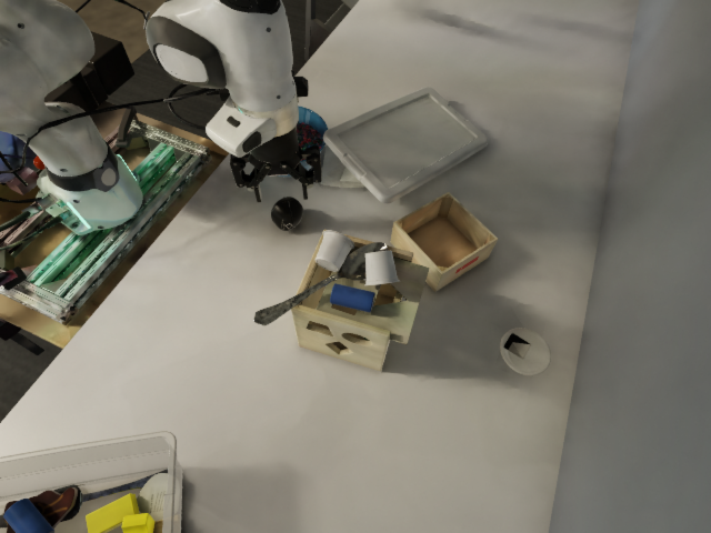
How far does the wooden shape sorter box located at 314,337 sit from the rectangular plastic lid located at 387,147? 442 mm
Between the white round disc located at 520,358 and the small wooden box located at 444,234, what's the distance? 264 mm
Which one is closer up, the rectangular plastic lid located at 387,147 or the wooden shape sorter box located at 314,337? the wooden shape sorter box
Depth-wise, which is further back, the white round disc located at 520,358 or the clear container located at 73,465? the white round disc
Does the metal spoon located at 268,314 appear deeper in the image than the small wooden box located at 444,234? no
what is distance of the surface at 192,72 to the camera 532 mm
